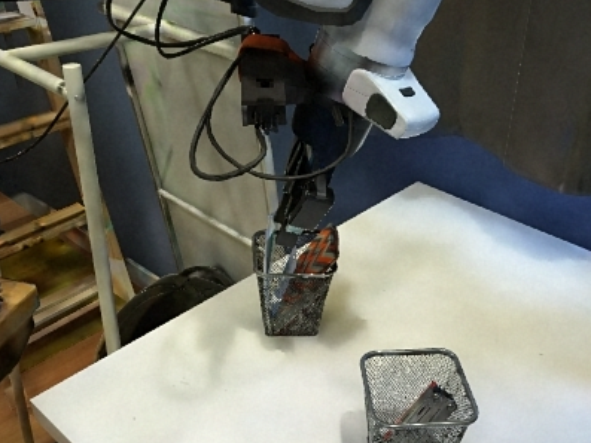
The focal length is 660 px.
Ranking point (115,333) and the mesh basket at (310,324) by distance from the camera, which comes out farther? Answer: point (115,333)
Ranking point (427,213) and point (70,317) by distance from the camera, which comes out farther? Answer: point (70,317)
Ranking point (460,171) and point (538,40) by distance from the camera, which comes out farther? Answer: point (460,171)
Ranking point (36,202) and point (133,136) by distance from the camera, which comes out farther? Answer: point (36,202)
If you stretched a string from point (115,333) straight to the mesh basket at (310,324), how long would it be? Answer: ~0.33 m
